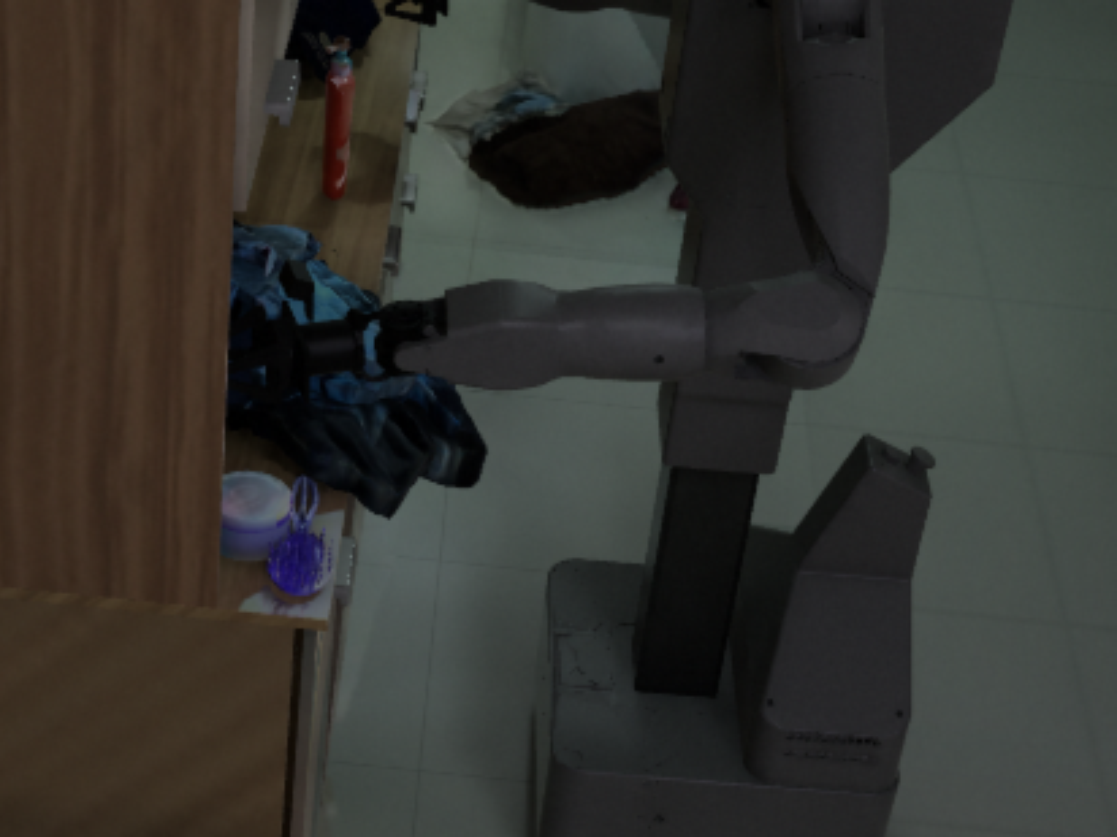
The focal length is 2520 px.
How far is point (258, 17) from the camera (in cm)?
240.8
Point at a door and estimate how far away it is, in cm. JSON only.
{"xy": [307, 792], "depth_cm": 297.4}
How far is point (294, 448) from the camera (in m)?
2.943
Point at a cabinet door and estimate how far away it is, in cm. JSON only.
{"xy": [253, 90], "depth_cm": 243.0}
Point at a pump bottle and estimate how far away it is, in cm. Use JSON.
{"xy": [342, 106], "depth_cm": 342.9}
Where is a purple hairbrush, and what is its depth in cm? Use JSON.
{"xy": [291, 559], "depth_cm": 282.5}
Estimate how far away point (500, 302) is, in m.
2.686
